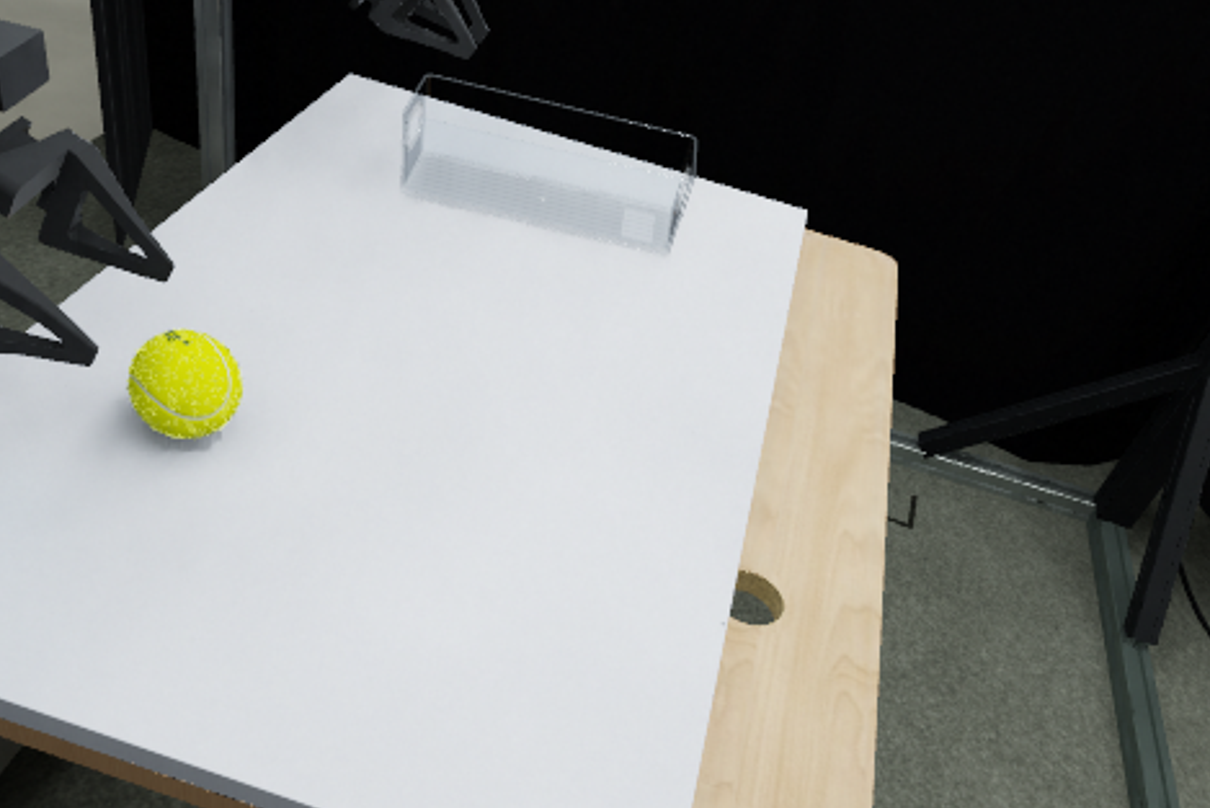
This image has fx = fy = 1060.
<question>Could you tell me the width of the yellow tennis ball?</question>
<answer>2.5in</answer>
<question>Can you estimate how long the clear plastic bin is?</question>
<answer>9.8in</answer>
<question>I want to know how far the clear plastic bin at pixel <558, 184> is from the yellow tennis ball at pixel <174, 370>.</question>
<answer>16.6in</answer>
